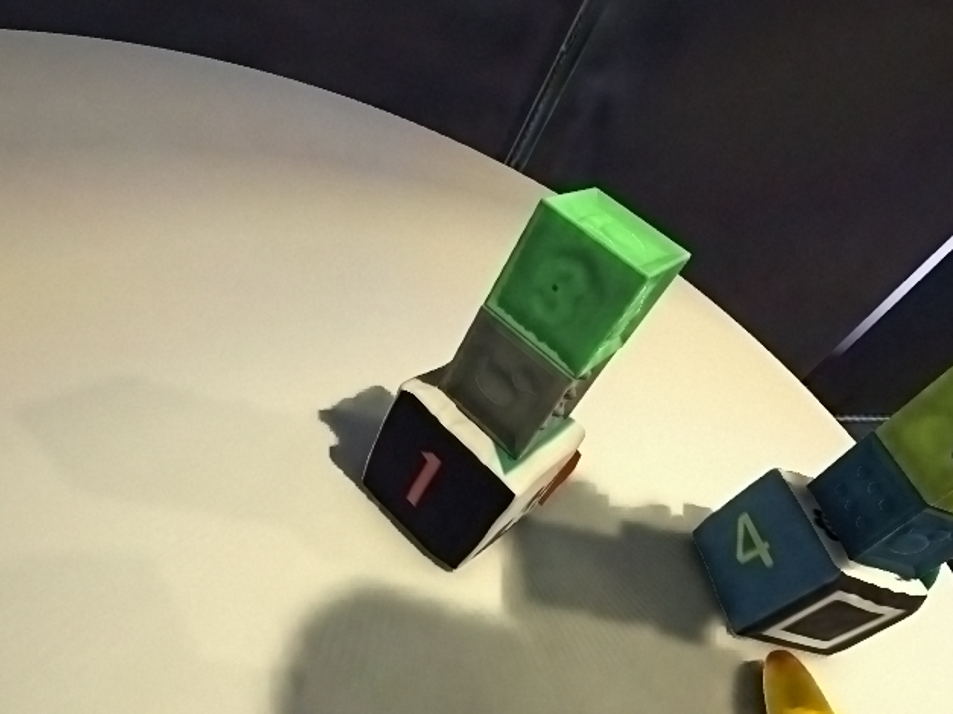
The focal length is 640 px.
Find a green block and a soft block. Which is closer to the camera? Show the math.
Green block: pixel (581, 254), depth ≈ 25.4 cm
Soft block: pixel (783, 603), depth ≈ 36.7 cm
Depths: 25.4 < 36.7
Closer: green block
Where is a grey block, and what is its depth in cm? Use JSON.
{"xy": [503, 382], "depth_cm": 29.6}
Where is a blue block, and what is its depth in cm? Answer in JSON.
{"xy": [885, 521], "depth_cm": 34.5}
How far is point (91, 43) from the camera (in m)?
0.625
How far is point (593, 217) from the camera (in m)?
0.268
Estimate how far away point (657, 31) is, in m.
0.985
